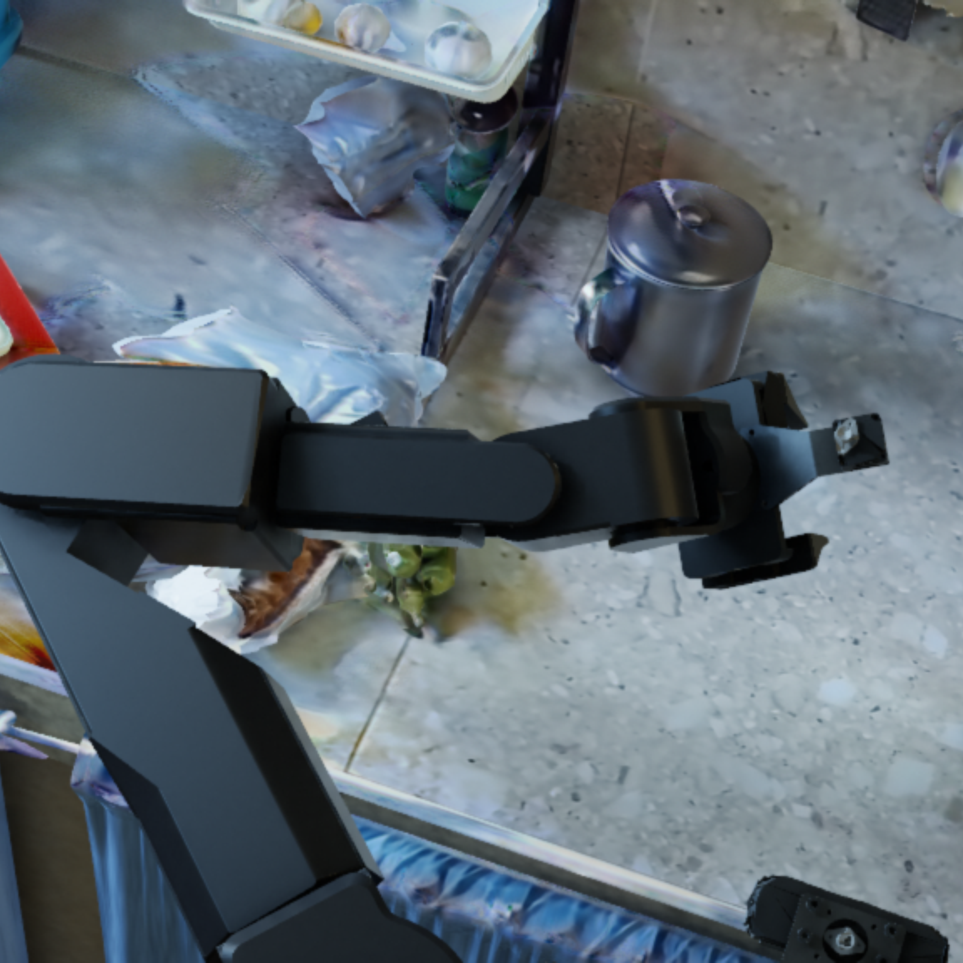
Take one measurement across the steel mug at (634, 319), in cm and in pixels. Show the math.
True size ≈ 13.2 cm
Endpoints: (576, 307), (742, 342)
Size in the image = sqrt((742 - 576)^2 + (342 - 307)^2) = 170 px
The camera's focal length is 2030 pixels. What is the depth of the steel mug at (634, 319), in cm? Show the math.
Depth = focal length * true size / size in the image = 2030 * 13.2 / 170 = 157.6 cm
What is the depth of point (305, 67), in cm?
167.7
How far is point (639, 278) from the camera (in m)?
1.460
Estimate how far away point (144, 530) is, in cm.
107.1
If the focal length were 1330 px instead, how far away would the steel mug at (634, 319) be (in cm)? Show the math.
Depth = focal length * true size / size in the image = 1330 * 13.2 / 170 = 103.3 cm
